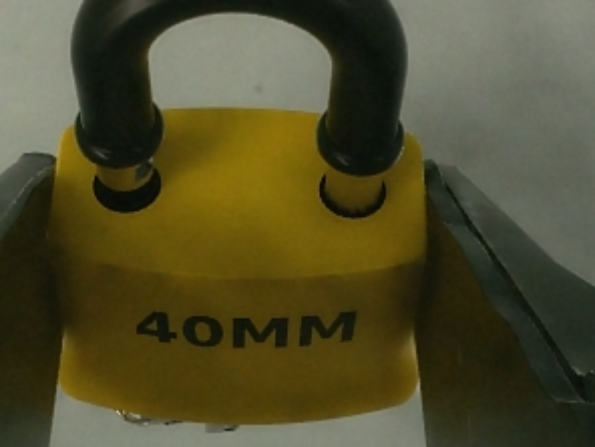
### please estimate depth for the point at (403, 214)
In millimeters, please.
The depth is 134 millimeters.

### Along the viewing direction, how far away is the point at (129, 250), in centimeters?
It's about 13.0 centimeters away.

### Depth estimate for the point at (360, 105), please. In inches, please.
That's 4.6 inches.

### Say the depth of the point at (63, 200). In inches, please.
5.2 inches.

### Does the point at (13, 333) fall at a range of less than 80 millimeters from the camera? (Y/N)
N

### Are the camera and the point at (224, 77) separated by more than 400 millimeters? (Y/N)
N

